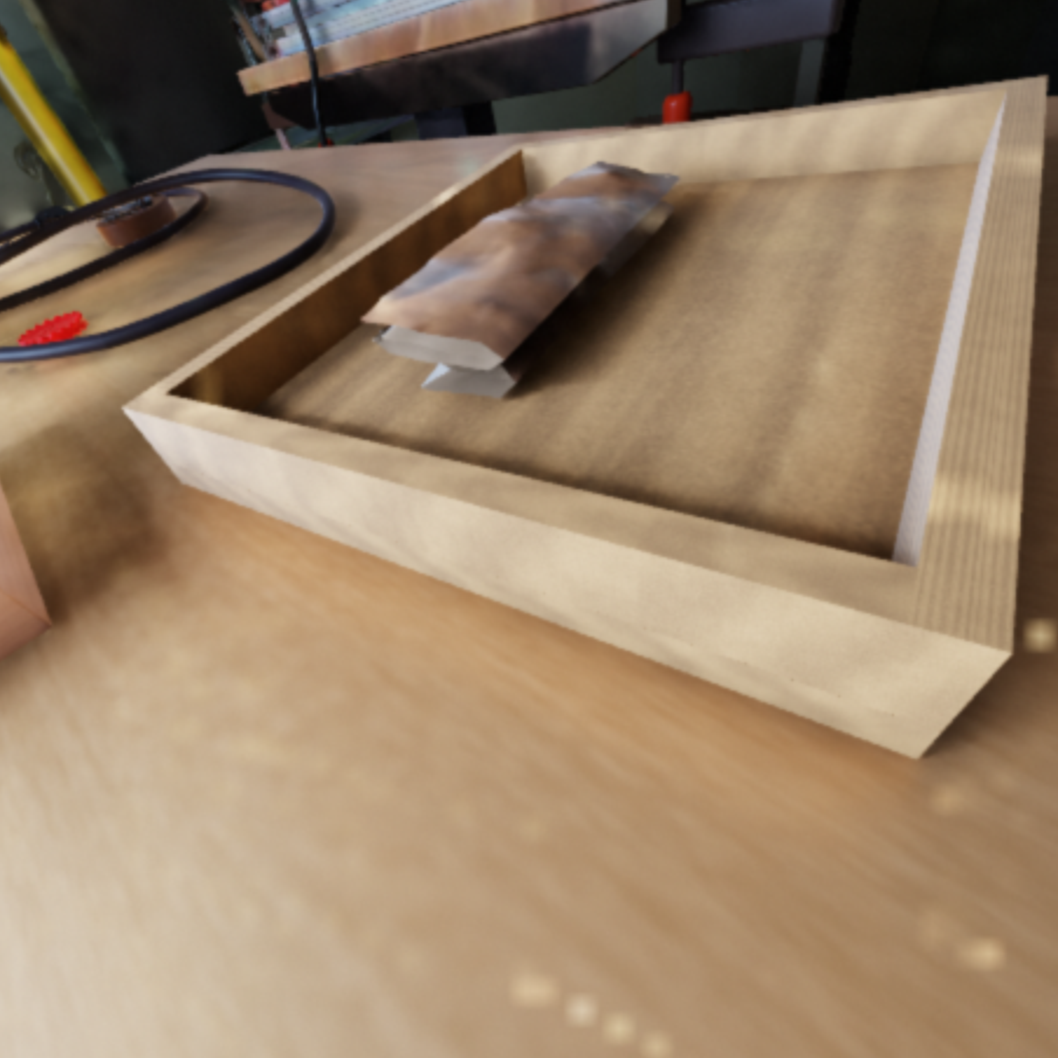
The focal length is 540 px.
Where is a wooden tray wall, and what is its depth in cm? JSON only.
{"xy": [834, 623], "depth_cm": 6.0}
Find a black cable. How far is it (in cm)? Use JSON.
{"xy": [129, 333], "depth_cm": 24.3}
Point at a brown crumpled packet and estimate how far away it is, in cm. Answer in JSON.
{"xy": [565, 258], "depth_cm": 13.8}
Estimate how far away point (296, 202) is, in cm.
37.4
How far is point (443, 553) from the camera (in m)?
0.098
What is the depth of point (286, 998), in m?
0.066
